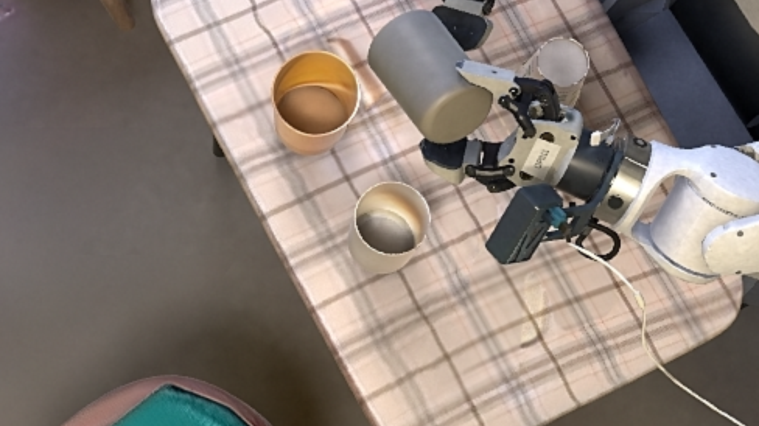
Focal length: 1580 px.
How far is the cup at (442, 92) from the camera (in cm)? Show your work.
True span ≈ 11.9 cm
Edges: (388, 22), (473, 132)
Span in pixels = √((473 - 388)² + (132 - 22)²) = 139 px
Distance from the camera = focal length × true span / span in pixels = 1580 × 11.9 / 139 = 135.3 cm
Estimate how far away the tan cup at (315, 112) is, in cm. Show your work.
True span ≈ 11.2 cm
Edges: (315, 50), (315, 155)
Span in pixels = 155 - 50 = 105 px
Distance from the camera = focal length × true span / span in pixels = 1580 × 11.2 / 105 = 168.5 cm
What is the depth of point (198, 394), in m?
1.629
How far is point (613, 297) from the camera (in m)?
1.605
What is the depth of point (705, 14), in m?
1.936
